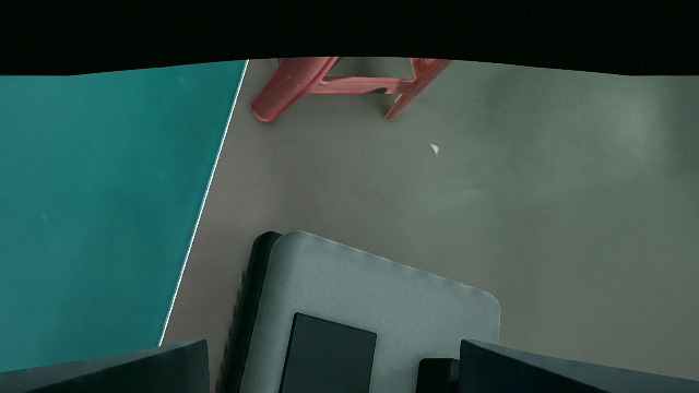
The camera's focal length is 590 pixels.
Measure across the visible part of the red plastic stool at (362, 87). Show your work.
Physical size ≈ 33.8 cm
Edge pixels: (263, 89), (428, 86)
Apparent size = √((428 - 263)² + (89 - 86)²) = 165 px
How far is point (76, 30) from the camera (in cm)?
1.8
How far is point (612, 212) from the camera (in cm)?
167.6
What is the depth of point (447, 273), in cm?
132.3
